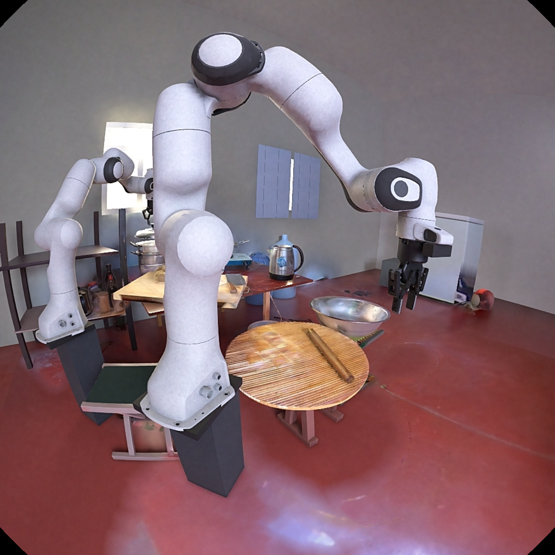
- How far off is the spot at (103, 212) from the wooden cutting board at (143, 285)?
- About 76.5 cm apart.
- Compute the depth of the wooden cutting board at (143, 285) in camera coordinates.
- About 116.0 cm.
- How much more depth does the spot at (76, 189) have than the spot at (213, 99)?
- By about 28.1 cm.
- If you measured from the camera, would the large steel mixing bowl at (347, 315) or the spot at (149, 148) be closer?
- It looks like the large steel mixing bowl at (347, 315) is nearer.
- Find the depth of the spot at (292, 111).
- Estimated at 39.4 cm.
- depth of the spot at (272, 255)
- Maybe 146.3 cm.
